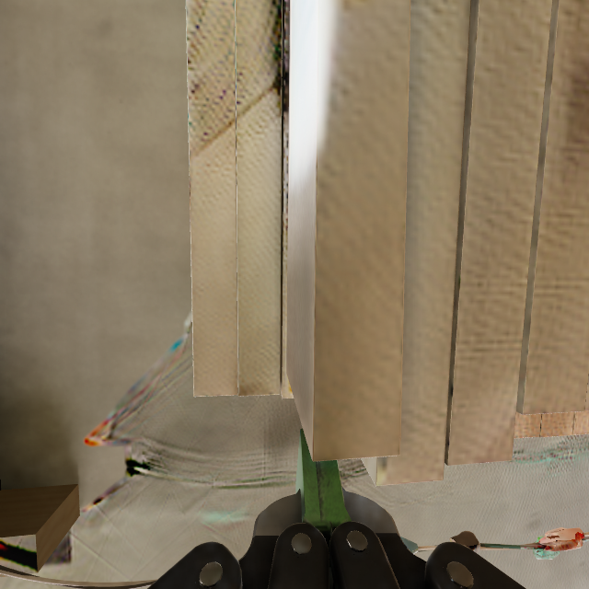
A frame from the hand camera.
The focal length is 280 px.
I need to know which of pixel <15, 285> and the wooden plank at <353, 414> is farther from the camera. pixel <15, 285>
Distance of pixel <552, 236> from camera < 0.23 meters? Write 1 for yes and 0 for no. 1
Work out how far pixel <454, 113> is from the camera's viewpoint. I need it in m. 0.101 meters
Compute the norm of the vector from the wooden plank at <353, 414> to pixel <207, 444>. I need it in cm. 35.8 centimeters
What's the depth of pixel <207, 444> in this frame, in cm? 37.4 centimeters
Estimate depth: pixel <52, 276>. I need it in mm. 335 millimeters
